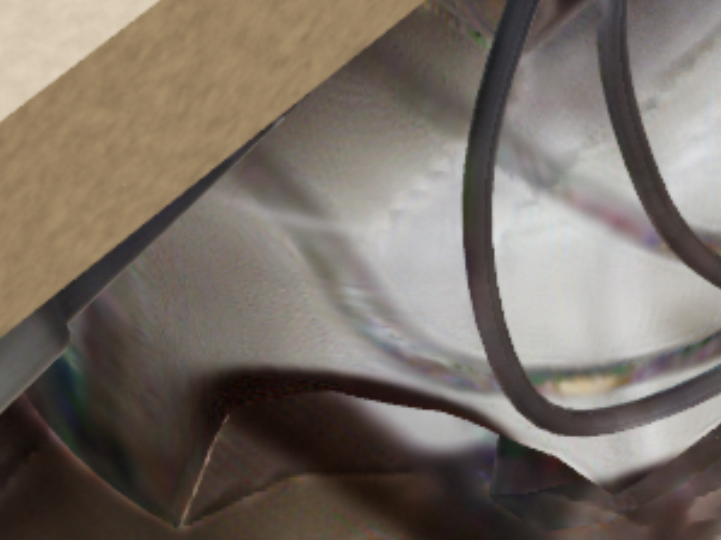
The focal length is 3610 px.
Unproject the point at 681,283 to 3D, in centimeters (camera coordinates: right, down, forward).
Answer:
(10.3, 0.4, 115.6)

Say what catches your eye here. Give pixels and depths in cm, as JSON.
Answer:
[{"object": "dark grey cable", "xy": [625, 104], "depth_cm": 101.4}]

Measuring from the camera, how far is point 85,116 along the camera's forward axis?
17.22 inches

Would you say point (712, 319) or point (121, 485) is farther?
point (121, 485)

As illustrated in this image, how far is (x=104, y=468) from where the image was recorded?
1.27 m

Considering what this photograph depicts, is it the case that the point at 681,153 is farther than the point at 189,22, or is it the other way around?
the point at 681,153

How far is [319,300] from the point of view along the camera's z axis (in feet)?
3.73

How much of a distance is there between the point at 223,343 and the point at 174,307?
0.064 feet

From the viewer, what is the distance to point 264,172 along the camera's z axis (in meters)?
1.13

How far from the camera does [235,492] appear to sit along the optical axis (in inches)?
49.99

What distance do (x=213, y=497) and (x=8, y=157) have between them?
0.84m

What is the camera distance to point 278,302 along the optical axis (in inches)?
44.98

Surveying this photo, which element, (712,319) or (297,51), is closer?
(297,51)

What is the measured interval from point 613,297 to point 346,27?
2.228 feet

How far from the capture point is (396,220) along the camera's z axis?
1122 mm

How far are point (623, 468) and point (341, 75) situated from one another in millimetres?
168

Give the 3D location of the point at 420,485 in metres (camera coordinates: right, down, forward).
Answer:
(0.021, 0.076, 1.269)

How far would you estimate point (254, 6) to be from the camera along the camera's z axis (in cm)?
45.2
